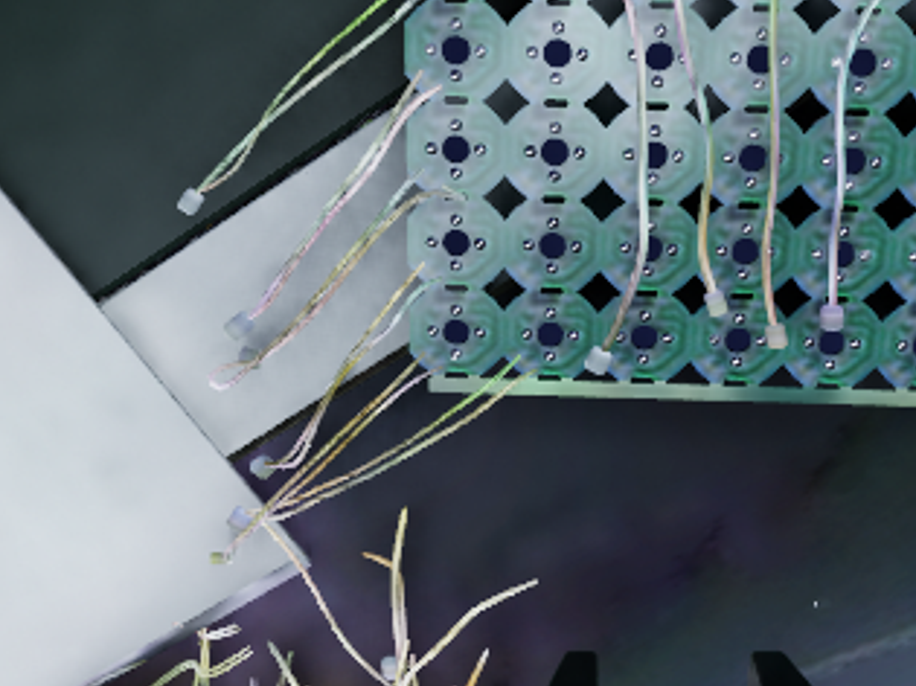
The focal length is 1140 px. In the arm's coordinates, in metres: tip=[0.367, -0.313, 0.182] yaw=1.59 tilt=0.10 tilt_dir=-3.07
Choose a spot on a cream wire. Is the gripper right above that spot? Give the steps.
Cream wire: at (774, 341)
Going straight down, the gripper lands at: (633, 363)
Gap right in the image ≈ 0.025 m
Gap up in the image ≈ 0.016 m
Image right, in the arm's axes = (cos(yaw), sin(yaw)) = (cos(1.59), sin(1.59)) = (-0.019, 1.000)
Image up, in the arm's axes = (-sin(yaw), cos(yaw)) = (-1.000, -0.019)
Move = gap right * image right + gap up * image up = 0.025 * (-0.019, 1.000) + 0.016 * (-1.000, -0.019) = (-0.016, 0.025) m
New position = tip + move = (0.367, -0.313) + (-0.016, 0.025) = (0.351, -0.288) m
Length of the move = sqrt((-0.016)^2 + 0.025^2) = 0.030 m
Lined up (within 0.02 m)? 0.030 >= 0.02, so no
